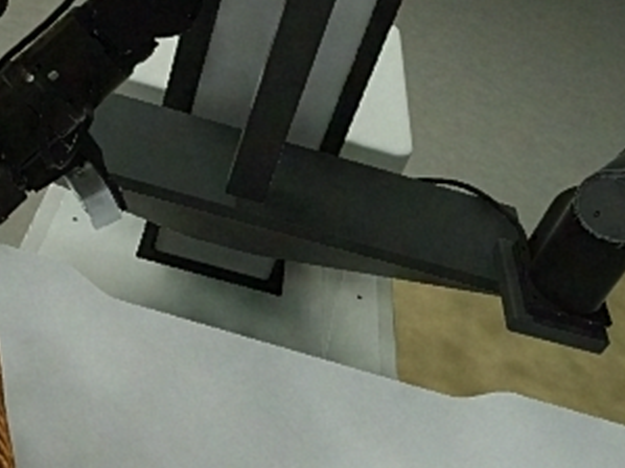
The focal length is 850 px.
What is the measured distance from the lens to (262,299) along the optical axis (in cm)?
105.3

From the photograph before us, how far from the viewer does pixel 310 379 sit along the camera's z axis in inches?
28.81

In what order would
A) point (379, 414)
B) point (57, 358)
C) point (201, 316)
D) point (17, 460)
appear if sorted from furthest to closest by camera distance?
point (201, 316) > point (379, 414) > point (57, 358) > point (17, 460)

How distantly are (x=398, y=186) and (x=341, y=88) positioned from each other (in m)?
0.13

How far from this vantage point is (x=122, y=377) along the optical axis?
2.188 feet

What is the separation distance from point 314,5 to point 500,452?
1.344ft

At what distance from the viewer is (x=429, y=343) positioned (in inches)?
77.40

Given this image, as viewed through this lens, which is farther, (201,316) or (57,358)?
(201,316)

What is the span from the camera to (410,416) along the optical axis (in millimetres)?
737

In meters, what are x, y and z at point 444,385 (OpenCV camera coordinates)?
(0.281, 0.327, 1.877)

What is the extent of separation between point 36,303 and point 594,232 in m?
0.48

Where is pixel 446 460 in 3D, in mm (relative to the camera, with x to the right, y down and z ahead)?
(108, 186, 713)

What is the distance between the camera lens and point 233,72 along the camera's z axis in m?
0.90

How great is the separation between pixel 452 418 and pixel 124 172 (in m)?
0.38

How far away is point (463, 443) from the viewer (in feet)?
2.40

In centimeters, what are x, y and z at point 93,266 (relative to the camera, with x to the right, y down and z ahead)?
(-26.4, 3.9, 100.1)

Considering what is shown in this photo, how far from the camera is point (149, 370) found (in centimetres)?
68.1

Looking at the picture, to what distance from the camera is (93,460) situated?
1.975ft

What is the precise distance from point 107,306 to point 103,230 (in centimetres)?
35.4

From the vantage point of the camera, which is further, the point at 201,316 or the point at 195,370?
the point at 201,316

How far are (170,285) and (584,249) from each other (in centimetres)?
48.3

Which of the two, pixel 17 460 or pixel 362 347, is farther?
pixel 362 347

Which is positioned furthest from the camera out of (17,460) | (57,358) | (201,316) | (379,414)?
(201,316)
